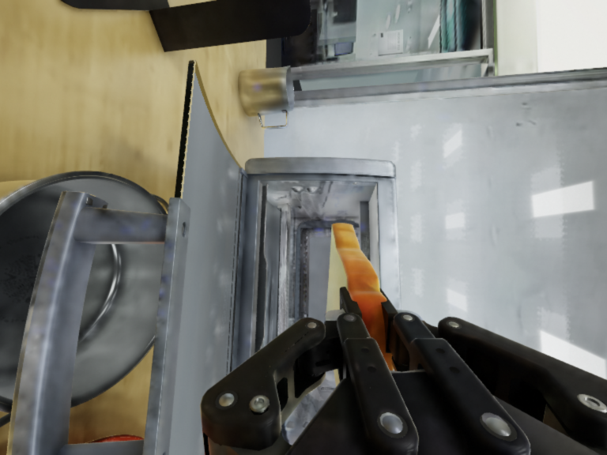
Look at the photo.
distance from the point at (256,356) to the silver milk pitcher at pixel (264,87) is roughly 43.9 centimeters
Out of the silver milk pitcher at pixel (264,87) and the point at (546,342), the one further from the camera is the point at (546,342).
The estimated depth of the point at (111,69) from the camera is 20.2 centimeters.
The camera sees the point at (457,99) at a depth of 71.1 centimeters.
